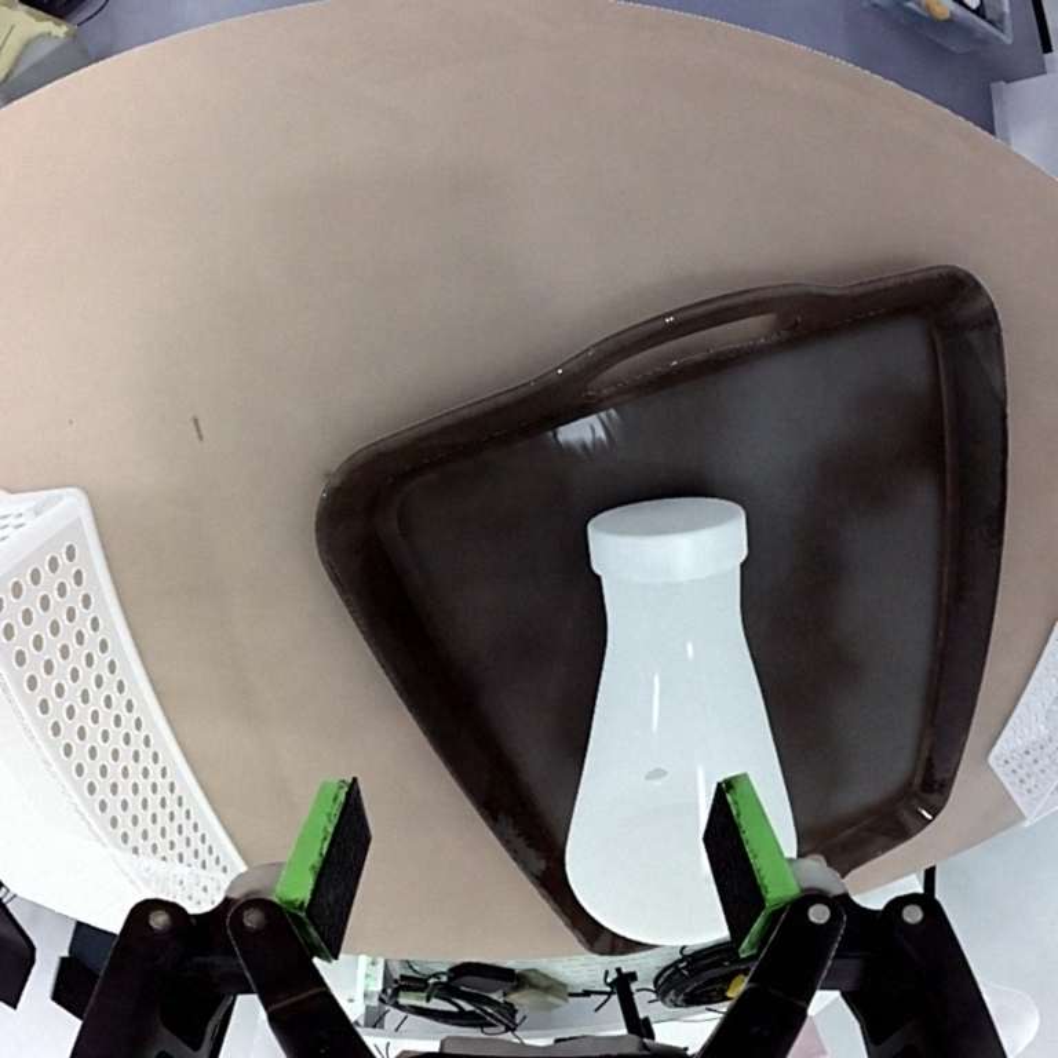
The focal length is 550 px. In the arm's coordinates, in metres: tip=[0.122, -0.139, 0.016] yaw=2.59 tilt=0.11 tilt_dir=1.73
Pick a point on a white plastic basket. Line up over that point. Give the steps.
White plastic basket: at (43, 799)
Spot straight below the gripper: (514, 601)
Gap right in the picture ≈ -0.228 m
Gap up in the picture ≈ -0.071 m
Picture right, in the arm's axes = (cos(yaw), sin(yaw)) = (cos(2.59), sin(2.59)) = (-0.852, 0.524)
Picture up, in the arm's axes = (-sin(yaw), cos(yaw)) = (-0.524, -0.852)
Move = gap right × picture right + gap up × picture up = -0.228 × (-0.852, 0.524) + (-0.071) × (-0.524, -0.852) = (0.231, -0.059) m
Target = tip + move = (0.122, -0.139) + (0.231, -0.059) = (0.353, -0.198) m
Distance to move = √(0.231² + (-0.059)²) = 0.238 m
Lined up before moving (within 0.02 m)? 0.238 ≥ 0.02, so no
